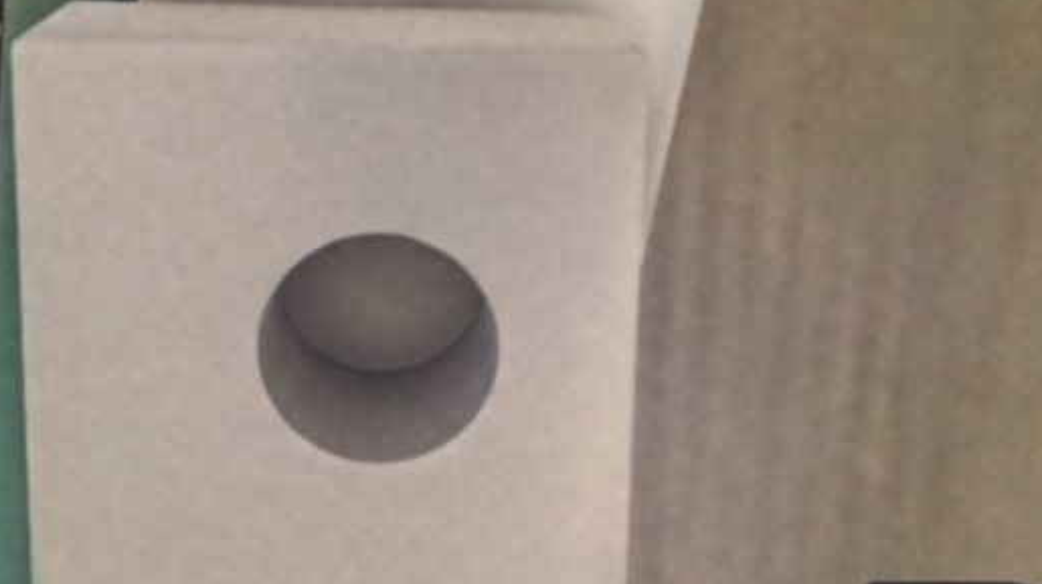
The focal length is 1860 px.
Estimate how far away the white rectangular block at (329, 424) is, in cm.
8.9
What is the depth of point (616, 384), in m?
0.089
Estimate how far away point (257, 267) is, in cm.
8.7
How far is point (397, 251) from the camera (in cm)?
10.2
